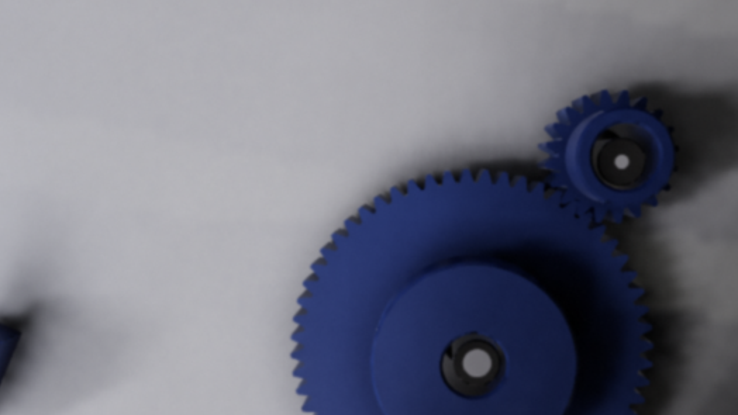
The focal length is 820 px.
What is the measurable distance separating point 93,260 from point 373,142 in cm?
5.6

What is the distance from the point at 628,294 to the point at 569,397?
22 millimetres

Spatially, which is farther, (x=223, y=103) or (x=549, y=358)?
(x=223, y=103)

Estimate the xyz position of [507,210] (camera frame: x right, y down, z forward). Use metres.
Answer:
(0.024, 0.000, 0.137)

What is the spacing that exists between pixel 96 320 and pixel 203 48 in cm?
5.4

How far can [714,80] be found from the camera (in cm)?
14.3

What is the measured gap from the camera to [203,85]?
0.150 m

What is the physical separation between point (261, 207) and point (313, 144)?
15 mm

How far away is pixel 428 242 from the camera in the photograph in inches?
5.46

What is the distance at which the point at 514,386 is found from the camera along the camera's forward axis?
0.129 metres

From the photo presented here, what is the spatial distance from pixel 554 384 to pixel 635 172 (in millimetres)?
36

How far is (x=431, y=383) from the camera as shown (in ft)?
0.425

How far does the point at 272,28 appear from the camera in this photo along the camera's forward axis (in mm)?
149

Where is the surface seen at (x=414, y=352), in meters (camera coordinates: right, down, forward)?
(0.007, 0.023, 0.129)

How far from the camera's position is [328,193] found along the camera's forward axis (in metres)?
0.150

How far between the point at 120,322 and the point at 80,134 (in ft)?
0.116

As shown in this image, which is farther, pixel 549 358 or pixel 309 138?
pixel 309 138

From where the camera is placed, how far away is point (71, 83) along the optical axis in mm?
152

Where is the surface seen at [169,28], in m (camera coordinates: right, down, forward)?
(-0.036, -0.032, 0.150)

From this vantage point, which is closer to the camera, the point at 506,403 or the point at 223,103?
the point at 506,403

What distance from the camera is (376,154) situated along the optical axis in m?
0.148
